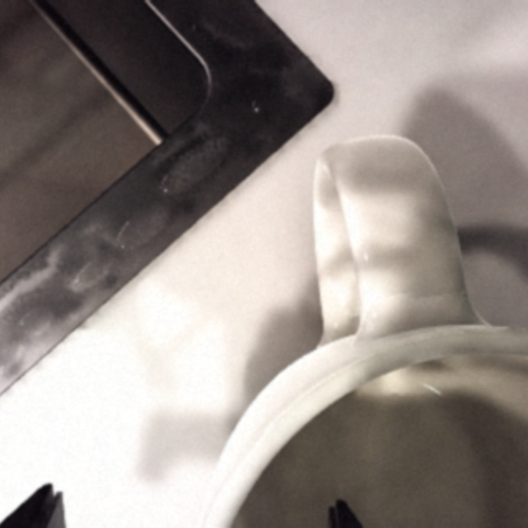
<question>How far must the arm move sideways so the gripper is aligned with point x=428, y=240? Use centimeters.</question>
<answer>3.7 cm right</answer>
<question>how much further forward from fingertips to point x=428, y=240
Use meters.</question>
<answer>roughly 0.016 m</answer>
